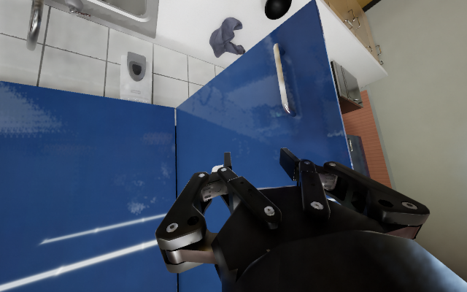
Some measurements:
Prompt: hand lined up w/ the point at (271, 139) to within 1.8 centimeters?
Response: Nope.

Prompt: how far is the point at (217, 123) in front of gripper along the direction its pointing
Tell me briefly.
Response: About 16.8 centimeters along the axis.

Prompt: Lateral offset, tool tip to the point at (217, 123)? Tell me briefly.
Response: 5.1 centimeters to the left to line up with the point at (217, 123).

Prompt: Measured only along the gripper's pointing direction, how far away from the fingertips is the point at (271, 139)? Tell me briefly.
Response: Roughly 5.7 centimeters.

